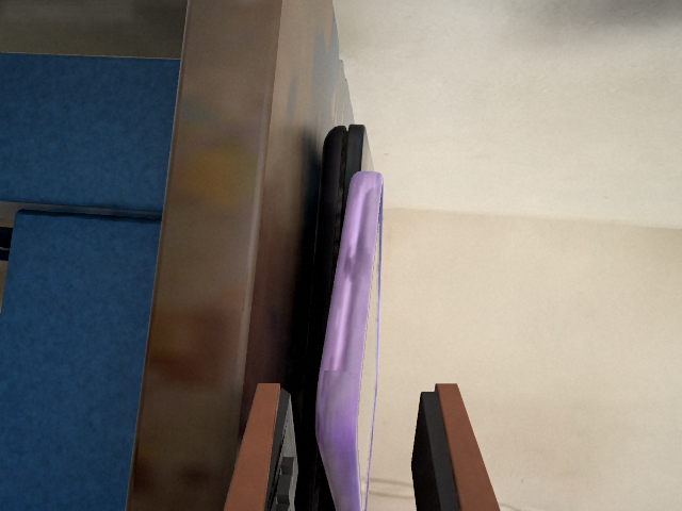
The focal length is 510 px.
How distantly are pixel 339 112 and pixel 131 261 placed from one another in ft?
0.416

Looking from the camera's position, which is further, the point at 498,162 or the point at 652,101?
the point at 498,162

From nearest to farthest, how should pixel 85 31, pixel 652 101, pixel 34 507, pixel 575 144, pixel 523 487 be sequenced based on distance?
pixel 34 507, pixel 85 31, pixel 652 101, pixel 575 144, pixel 523 487

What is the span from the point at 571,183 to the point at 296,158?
21.42 inches

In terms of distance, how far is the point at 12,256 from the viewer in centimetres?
19.7

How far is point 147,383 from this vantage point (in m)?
0.117

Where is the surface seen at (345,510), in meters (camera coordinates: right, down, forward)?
(0.002, 0.083, 0.166)

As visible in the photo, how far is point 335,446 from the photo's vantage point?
112 millimetres

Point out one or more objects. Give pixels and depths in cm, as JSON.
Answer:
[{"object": "phone", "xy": [357, 281], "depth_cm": 12.4}]

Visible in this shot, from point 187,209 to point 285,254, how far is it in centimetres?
3.8

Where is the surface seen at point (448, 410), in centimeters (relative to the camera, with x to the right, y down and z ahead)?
(2.0, 2.9, 9.5)

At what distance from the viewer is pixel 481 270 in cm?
89.4

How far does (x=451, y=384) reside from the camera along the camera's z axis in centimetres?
10.0

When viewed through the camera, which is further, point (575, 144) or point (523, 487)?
point (523, 487)

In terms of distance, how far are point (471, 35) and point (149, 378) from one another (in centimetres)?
25.9

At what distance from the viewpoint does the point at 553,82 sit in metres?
0.342

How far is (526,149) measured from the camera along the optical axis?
49.5 centimetres

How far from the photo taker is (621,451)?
846 millimetres
